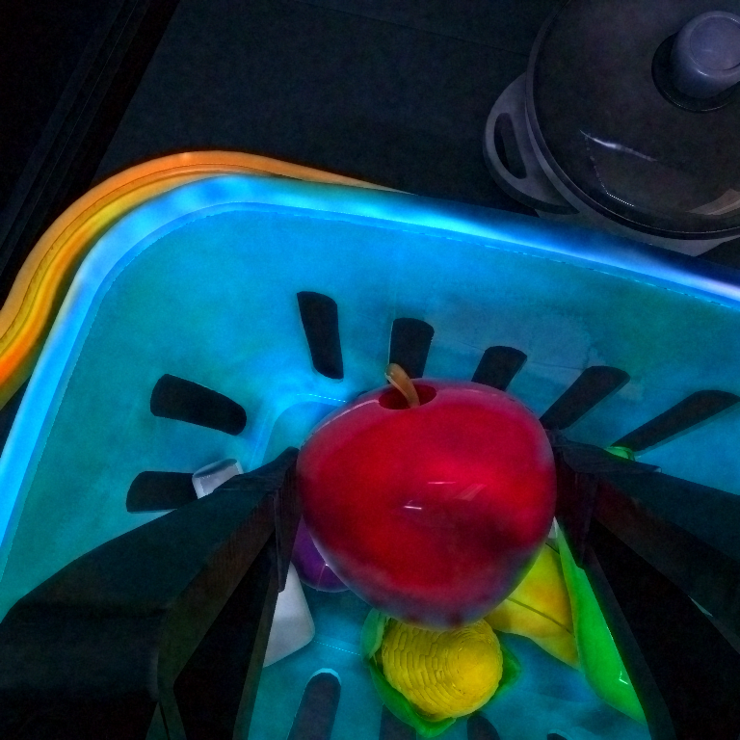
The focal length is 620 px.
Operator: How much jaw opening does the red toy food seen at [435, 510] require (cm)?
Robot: 5.0
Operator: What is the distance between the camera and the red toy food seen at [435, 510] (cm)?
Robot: 11.1
